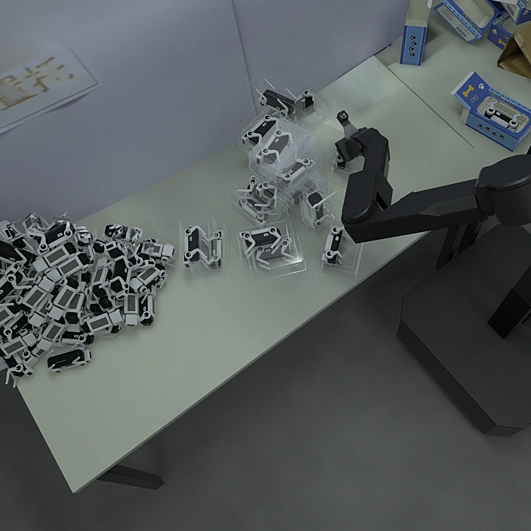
Let me know whether the dog tray @ (279, 242) exceeds 1 foot in width. Answer yes or no.
no
Looking at this photo, what's the depth of the dog tray @ (279, 242)? Reply in plain English.
5.6 feet or so.
Of the two, the robot dog tray @ (305, 124) and the robot dog @ (11, 254), which is closest to the camera? Reply in plain English.
I'd say the robot dog.
